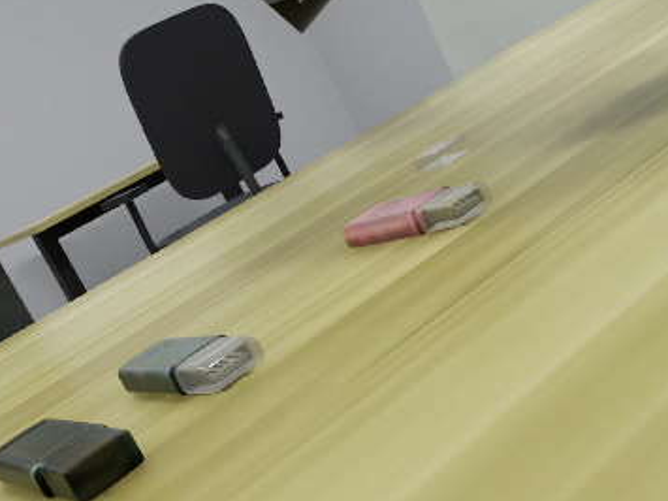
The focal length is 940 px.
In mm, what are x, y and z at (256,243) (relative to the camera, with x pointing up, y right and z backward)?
(3, -33, -402)

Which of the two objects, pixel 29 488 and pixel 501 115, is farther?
pixel 501 115

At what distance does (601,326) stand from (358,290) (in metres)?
0.101

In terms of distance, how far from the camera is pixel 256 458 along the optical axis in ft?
0.551

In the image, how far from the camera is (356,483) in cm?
14.0

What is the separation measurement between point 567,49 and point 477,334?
1.268 ft

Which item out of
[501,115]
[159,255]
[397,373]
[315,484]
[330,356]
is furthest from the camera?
[159,255]

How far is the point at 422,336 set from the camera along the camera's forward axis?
0.188 metres

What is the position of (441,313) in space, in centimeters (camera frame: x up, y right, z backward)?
(-1.3, 2.2, -19.6)

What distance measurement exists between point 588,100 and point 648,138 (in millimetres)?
99

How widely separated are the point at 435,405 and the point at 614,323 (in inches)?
1.23

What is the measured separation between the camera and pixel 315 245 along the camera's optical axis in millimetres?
334

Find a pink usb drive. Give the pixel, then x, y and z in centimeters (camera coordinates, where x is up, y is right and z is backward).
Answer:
(369, 225), at (0.8, 1.1, -28.3)

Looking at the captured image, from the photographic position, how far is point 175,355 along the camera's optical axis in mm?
236

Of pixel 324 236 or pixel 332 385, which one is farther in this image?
pixel 324 236

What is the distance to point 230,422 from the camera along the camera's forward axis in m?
0.194

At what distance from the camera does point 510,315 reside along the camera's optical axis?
6.90 inches

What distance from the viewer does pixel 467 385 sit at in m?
0.154
